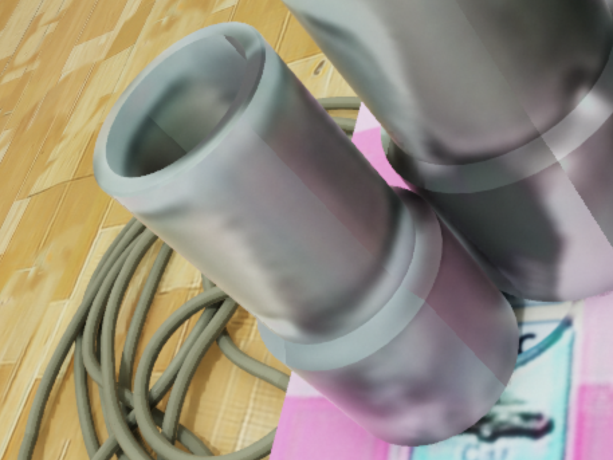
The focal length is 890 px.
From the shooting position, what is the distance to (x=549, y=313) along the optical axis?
7.61 inches

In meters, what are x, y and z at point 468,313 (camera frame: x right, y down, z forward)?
(0.032, 0.016, 0.176)

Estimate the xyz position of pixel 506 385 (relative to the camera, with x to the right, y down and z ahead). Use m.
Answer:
(0.042, 0.033, 0.188)

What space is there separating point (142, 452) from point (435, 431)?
1.731 ft

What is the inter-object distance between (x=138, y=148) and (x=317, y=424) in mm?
87

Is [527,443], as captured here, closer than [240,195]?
No

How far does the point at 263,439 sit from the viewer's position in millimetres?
611

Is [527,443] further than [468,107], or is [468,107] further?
[527,443]

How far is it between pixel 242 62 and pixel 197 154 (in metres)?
0.029

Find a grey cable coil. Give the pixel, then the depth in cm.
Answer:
[243, 456], 61.5 cm

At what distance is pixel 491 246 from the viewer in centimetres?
18.2

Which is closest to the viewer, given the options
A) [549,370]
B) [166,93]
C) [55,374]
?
[166,93]

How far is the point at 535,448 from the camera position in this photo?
0.582ft

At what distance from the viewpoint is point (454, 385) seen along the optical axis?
17.8 centimetres

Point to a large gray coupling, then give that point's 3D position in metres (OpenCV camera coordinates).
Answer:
(349, 301), at (0.008, 0.013, 0.160)

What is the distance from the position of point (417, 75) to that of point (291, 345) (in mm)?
58

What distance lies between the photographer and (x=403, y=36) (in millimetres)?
143

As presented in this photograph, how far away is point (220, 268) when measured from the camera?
5.99 inches

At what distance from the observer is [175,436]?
0.694 meters
